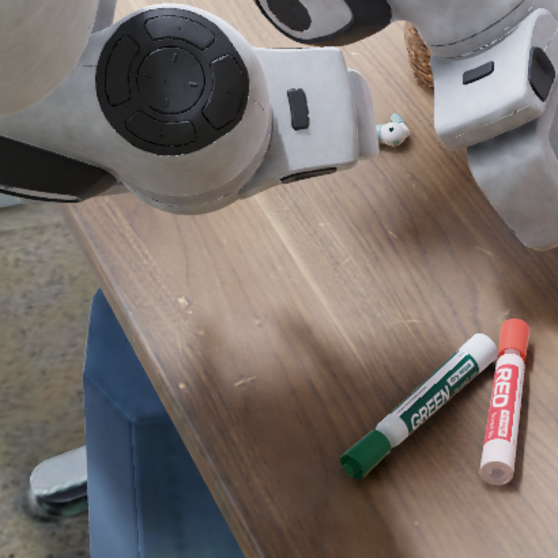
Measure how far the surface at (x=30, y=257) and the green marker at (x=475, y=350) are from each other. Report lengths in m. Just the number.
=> 1.62
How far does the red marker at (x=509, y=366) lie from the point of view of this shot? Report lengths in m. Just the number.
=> 1.49
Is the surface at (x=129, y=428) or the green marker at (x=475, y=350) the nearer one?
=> green marker at (x=475, y=350)
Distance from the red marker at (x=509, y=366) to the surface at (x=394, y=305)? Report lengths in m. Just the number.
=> 0.11
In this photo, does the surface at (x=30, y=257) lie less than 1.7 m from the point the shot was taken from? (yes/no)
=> No
